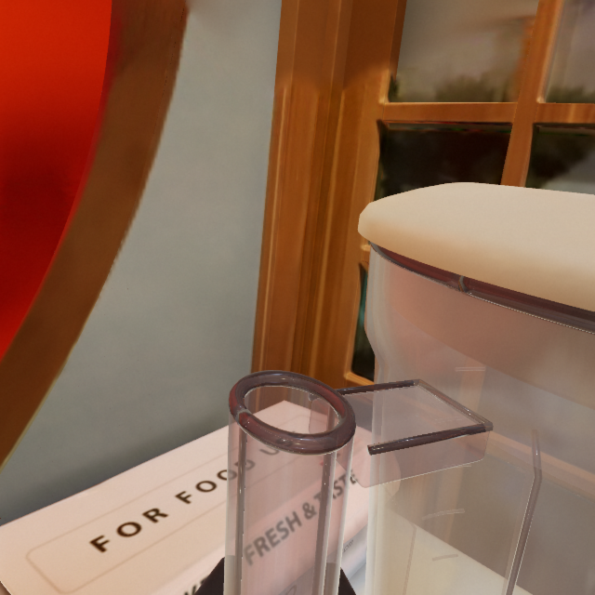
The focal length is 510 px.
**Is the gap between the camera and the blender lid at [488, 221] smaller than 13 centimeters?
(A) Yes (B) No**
A

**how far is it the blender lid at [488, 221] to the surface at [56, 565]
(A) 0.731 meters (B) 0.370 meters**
B

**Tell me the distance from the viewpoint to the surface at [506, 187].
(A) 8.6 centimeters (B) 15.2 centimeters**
A

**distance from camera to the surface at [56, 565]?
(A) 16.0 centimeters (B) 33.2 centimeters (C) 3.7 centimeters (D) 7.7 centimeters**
B

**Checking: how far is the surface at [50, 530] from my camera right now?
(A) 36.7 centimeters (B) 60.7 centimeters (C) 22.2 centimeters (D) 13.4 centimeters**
A

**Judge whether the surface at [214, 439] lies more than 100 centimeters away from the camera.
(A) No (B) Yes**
A

